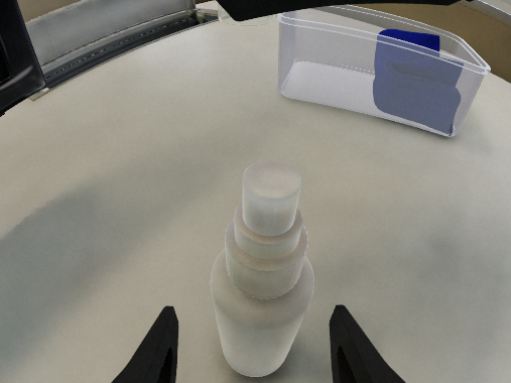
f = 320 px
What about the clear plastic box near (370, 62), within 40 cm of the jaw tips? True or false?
True
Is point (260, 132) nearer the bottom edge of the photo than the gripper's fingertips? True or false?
False
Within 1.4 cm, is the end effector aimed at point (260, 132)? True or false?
False
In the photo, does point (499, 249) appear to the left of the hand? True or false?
False
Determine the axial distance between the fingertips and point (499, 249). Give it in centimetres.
7 cm
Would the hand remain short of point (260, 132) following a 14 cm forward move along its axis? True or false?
True
